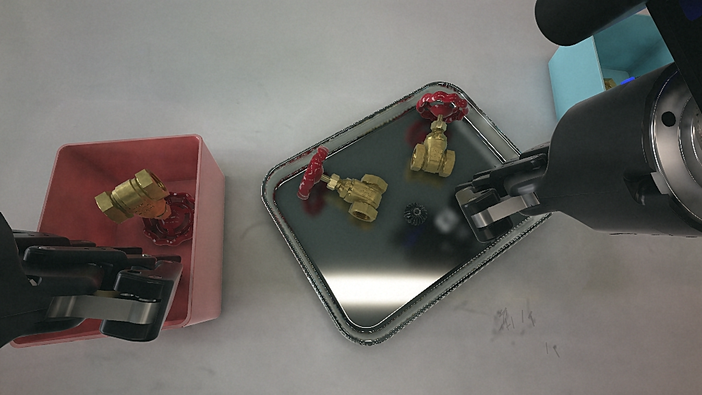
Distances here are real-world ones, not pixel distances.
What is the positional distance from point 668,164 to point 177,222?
0.310m

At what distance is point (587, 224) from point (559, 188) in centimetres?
2.5

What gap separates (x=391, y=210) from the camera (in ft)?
0.929

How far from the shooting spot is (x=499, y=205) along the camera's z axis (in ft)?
0.594

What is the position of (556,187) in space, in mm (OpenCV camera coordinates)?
(105, -5, 154)

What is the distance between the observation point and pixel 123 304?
0.130 meters

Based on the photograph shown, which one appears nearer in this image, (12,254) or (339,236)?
(12,254)

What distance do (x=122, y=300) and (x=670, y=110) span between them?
9.24 inches

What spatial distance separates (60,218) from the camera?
21.8cm

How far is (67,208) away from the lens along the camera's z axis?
22.4 cm

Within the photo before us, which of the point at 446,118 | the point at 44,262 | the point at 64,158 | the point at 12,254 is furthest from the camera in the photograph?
the point at 446,118

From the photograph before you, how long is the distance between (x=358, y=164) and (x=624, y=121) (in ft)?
0.673

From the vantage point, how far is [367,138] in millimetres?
310

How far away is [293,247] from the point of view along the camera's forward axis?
248 millimetres

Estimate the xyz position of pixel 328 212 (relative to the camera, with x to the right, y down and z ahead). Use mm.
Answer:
(-21, 14, 280)

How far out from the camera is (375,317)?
0.818 ft
